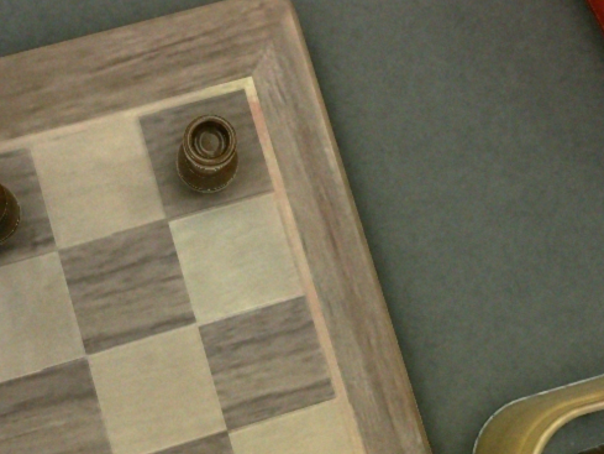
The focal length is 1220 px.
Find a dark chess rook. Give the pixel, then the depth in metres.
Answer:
(208, 172), 0.326 metres

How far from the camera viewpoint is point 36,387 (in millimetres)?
326

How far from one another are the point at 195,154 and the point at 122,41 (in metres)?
0.053

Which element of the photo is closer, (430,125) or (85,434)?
(85,434)

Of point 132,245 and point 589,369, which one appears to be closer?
point 132,245

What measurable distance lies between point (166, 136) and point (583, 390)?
0.137 meters

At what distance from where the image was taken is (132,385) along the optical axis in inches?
12.92

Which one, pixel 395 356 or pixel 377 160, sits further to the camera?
pixel 377 160

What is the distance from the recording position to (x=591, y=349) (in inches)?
14.58

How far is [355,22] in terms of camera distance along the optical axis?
0.377 m

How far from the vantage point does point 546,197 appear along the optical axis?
1.231ft

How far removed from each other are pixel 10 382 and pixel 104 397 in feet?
0.082

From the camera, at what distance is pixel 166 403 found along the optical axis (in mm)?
328

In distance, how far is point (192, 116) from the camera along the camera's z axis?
13.40 inches

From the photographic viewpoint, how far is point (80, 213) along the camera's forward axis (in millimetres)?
333

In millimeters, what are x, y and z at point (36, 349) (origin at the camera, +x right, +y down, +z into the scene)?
(-71, 33, 327)

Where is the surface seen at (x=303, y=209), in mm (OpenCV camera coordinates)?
(0, -5, 340)
